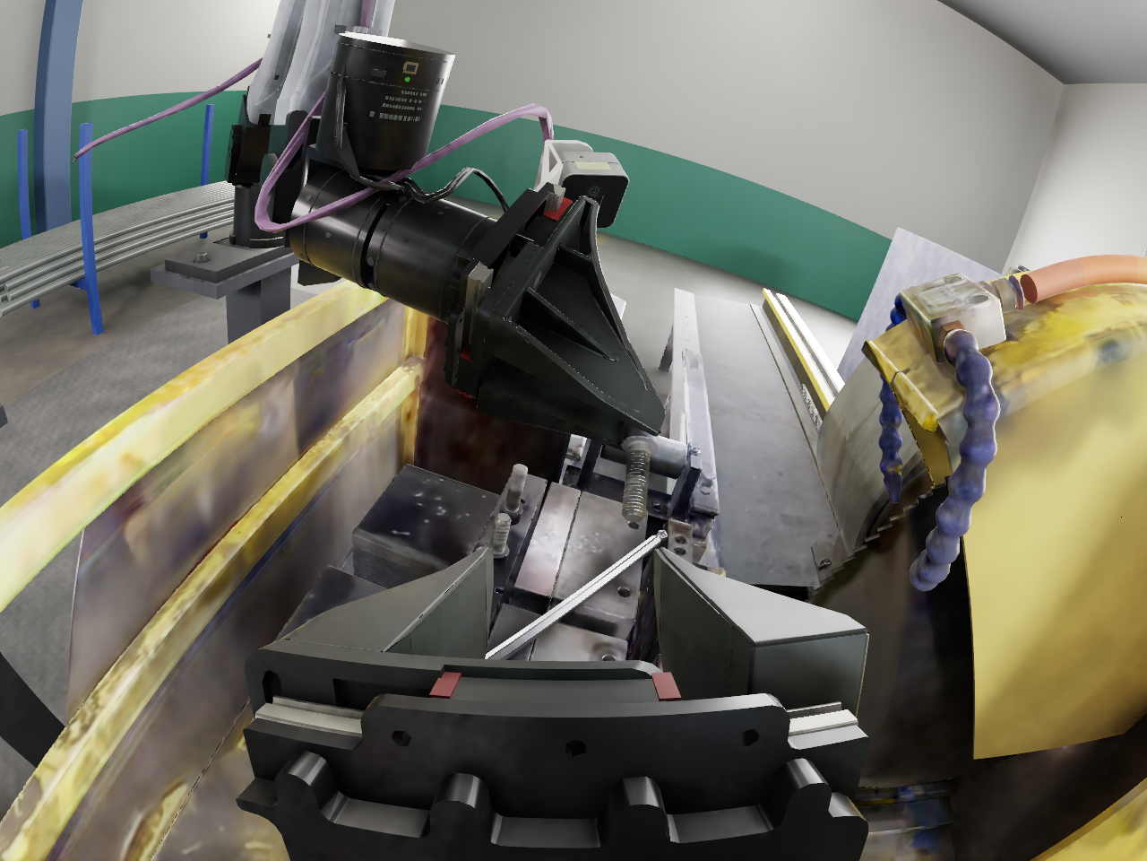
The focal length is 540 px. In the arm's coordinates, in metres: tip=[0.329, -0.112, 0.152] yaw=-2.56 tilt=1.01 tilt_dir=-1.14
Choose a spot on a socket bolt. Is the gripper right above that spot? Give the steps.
Socket bolt: at (636, 480)
Spot straight below the gripper: (505, 766)
Offset right in the picture ~ 0.026 m
Offset up in the picture ~ 0.068 m
Picture right, in the arm's axes = (cos(yaw), sin(yaw)) = (cos(-2.56), sin(-2.56)) = (-0.836, -0.549)
Picture up, in the arm's axes = (-sin(yaw), cos(yaw)) = (0.549, -0.836)
Move = offset right * picture right + offset up * picture up = 0.026 * (-0.836, -0.549) + 0.068 * (0.549, -0.836) = (0.016, -0.071) m
New position = tip + move = (0.329, -0.112) + (0.016, -0.071) = (0.345, -0.183) m
Distance to move = sqrt(0.016**2 + (-0.071)**2) = 0.073 m
Lined up (within 0.02 m)? 0.073 >= 0.02, so no
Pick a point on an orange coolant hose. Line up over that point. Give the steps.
Orange coolant hose: at (1040, 290)
Spot straight below the gripper: (505, 766)
Offset right in the picture ~ 0.182 m
Offset up in the picture ~ 0.077 m
Picture right, in the arm's axes = (cos(yaw), sin(yaw)) = (cos(-2.56), sin(-2.56)) = (-0.836, -0.549)
Picture up, in the arm's axes = (-sin(yaw), cos(yaw)) = (0.549, -0.836)
Move = offset right * picture right + offset up * picture up = 0.182 * (-0.836, -0.549) + 0.077 * (0.549, -0.836) = (-0.110, -0.164) m
New position = tip + move = (0.329, -0.112) + (-0.110, -0.164) = (0.219, -0.276) m
Distance to move = sqrt((-0.110)**2 + (-0.164)**2) = 0.197 m
Lined up before moving (within 0.02 m)? 0.197 >= 0.02, so no
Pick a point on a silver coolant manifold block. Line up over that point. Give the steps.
Silver coolant manifold block: at (979, 313)
Spot straight below the gripper: (505, 766)
Offset right in the picture ~ 0.145 m
Offset up in the picture ~ 0.071 m
Picture right, in the arm's axes = (cos(yaw), sin(yaw)) = (cos(-2.56), sin(-2.56)) = (-0.836, -0.549)
Picture up, in the arm's axes = (-sin(yaw), cos(yaw)) = (0.549, -0.836)
Move = offset right * picture right + offset up * picture up = 0.145 * (-0.836, -0.549) + 0.071 * (0.549, -0.836) = (-0.082, -0.139) m
New position = tip + move = (0.329, -0.112) + (-0.082, -0.139) = (0.247, -0.251) m
Distance to move = sqrt((-0.082)**2 + (-0.139)**2) = 0.161 m
Lined up before moving (within 0.02 m)? 0.161 >= 0.02, so no
